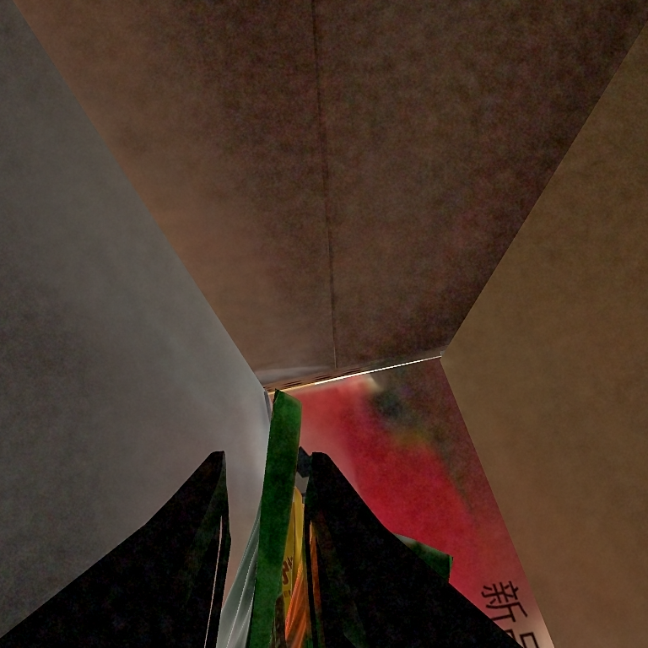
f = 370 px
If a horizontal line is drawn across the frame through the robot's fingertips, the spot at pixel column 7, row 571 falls below it.
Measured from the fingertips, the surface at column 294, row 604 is 11.3 cm away.
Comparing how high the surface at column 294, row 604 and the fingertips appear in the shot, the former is lower.
